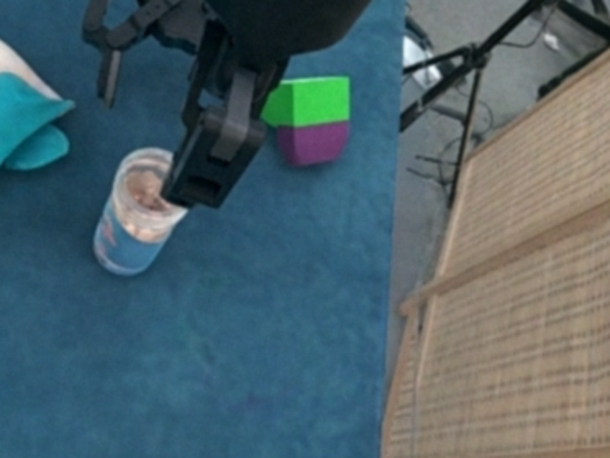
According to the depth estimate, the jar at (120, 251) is 1.4 feet from the camera.
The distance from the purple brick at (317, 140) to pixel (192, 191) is 1.0 feet.
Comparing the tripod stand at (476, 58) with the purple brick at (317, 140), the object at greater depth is the tripod stand.
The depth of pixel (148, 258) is 1.4 feet.
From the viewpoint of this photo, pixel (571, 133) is 4.6 feet away.
